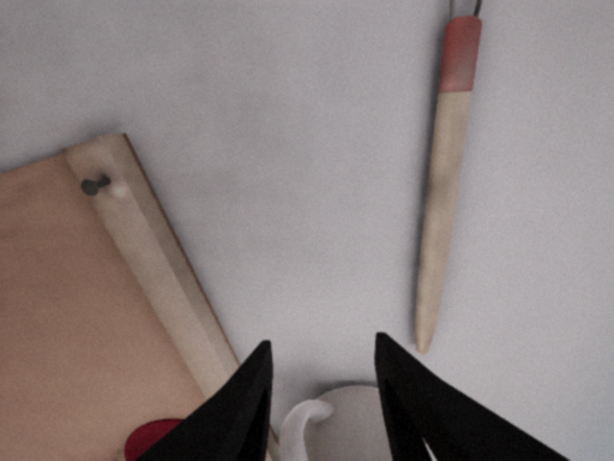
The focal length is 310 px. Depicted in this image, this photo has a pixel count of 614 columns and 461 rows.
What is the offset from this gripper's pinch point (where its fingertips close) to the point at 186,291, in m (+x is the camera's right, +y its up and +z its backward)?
(-0.071, 0.010, -0.058)

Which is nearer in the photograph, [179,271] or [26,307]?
[179,271]

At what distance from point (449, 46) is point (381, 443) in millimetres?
201

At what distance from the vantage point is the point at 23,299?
0.186 m

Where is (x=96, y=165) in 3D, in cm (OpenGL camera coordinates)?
(-9.5, 3.0, -14.0)

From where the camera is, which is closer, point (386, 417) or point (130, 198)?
point (386, 417)

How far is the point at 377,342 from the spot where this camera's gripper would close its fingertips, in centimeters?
1.9

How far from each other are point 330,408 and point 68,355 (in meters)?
0.174

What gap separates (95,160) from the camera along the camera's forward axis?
0.139 meters

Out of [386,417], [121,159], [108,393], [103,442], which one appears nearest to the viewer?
[386,417]

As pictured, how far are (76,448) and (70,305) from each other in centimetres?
13.9

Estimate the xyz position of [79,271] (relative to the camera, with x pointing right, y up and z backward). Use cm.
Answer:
(-13.1, -2.4, -17.8)

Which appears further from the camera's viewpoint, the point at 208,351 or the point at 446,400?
the point at 208,351

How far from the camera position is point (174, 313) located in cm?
17.1

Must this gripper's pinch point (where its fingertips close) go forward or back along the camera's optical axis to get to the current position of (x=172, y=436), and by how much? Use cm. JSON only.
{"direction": "back", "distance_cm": 5.1}

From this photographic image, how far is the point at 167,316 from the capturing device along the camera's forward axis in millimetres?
172

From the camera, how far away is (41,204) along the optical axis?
0.534 ft

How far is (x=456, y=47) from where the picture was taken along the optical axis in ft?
0.417

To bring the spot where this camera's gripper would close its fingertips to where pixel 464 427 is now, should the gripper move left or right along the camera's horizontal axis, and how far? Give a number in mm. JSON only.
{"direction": "right", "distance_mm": 22}

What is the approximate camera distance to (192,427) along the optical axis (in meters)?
0.061

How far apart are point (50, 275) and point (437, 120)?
22.5 centimetres

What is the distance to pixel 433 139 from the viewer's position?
5.74 inches

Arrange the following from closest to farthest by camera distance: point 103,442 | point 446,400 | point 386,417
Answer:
1. point 446,400
2. point 386,417
3. point 103,442

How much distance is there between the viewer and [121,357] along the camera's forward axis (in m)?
0.203

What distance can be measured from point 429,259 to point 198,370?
0.492 feet

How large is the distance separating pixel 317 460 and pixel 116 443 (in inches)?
6.61

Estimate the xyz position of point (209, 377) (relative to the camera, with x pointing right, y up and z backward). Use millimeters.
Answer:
(-60, -90, -190)
